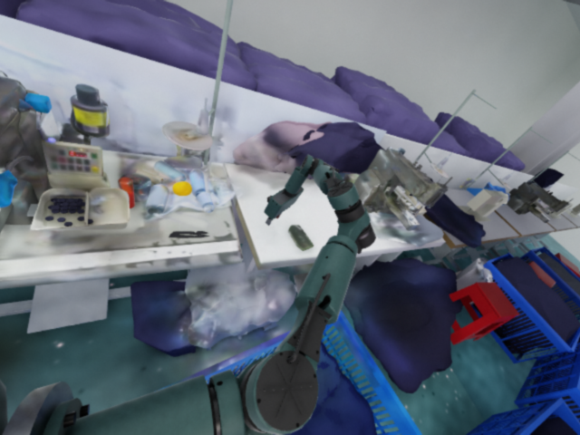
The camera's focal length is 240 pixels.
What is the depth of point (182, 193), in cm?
89.5
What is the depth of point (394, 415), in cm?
102.2
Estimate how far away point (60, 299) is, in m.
1.084
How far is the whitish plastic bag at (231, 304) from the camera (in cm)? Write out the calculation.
Real span ≈ 49.5 cm
Edges: (191, 310), (295, 295)
Span in the image = sqrt((295 - 191)^2 + (310 - 295)^2) = 105 px
Depth = focal length * real span / span in the image = 240 * 49.5 / 105 = 113.1 cm
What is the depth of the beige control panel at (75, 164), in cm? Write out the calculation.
Real span ≈ 12.1 cm
Edges: (75, 143), (76, 187)
Span in the image = sqrt((76 - 75)^2 + (187 - 143)^2) = 44 px
Depth = focal length * real span / span in the image = 240 * 12.1 / 44 = 66.0 cm
